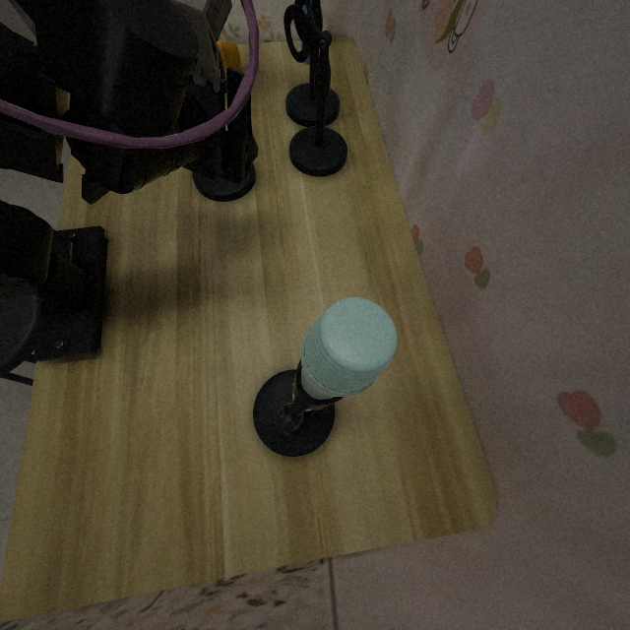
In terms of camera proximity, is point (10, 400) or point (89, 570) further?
point (10, 400)

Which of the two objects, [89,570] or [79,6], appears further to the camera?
[89,570]

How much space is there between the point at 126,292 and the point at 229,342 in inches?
7.37

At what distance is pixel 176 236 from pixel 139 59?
0.34m

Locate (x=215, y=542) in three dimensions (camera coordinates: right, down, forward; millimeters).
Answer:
(-123, 281, 324)

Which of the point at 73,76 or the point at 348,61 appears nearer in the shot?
the point at 73,76

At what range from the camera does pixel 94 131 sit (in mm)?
147

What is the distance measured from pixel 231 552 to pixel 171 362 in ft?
0.84

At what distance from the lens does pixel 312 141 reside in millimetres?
502

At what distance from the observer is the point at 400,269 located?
45.0 cm

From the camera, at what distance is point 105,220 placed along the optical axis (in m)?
0.46

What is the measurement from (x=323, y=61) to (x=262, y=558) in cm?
66.3

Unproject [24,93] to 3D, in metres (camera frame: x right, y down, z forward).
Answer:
(-0.182, -0.139, 0.165)

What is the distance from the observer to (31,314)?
0.68 metres

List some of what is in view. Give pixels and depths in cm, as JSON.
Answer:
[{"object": "mint green microphone", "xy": [351, 328], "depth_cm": 11.6}]

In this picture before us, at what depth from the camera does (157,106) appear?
0.555 ft

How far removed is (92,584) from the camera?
1.010ft

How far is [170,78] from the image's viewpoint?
158mm
